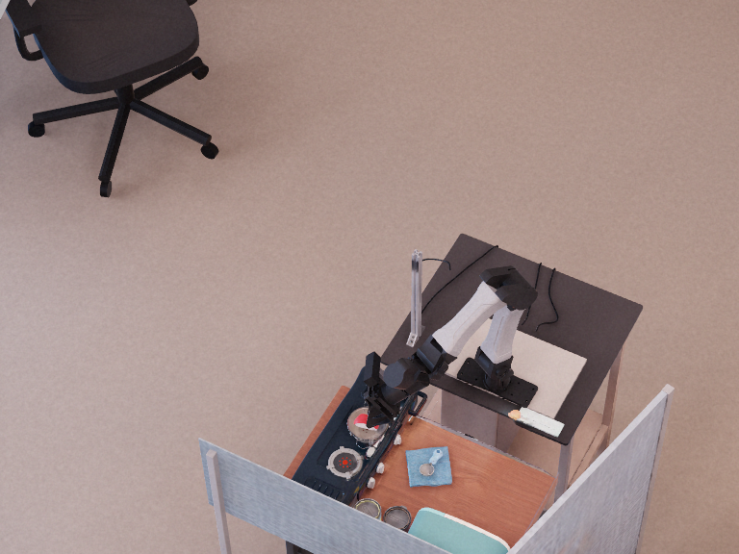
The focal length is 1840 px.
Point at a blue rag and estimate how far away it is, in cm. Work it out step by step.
Location: (412, 456)
Endpoints: (408, 470), (450, 464)
Span in the image = sqrt((450 - 408)^2 + (470 - 464)^2) = 42 px
Real span: about 10.4 cm
Depth = focal length * real span / span in the image = 1840 * 10.4 / 42 = 455.6 cm
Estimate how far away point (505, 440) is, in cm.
507.0
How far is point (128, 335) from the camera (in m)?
5.63
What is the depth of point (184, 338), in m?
5.62
